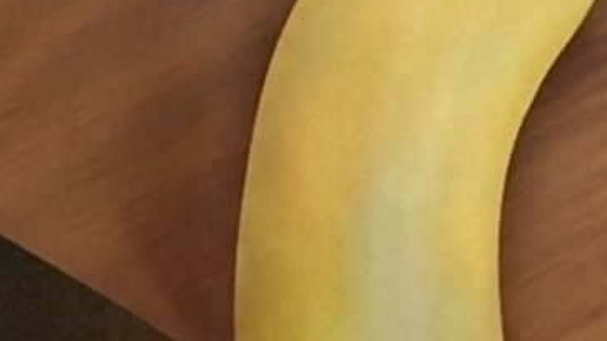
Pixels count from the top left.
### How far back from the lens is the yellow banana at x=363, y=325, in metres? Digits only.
0.071

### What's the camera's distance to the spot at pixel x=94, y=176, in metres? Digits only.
0.106

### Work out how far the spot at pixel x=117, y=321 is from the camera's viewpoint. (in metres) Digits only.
0.066

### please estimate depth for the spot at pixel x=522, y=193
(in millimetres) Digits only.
100

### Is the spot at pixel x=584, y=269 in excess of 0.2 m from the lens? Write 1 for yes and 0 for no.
0

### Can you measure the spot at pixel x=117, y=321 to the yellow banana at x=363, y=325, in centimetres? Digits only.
2.2

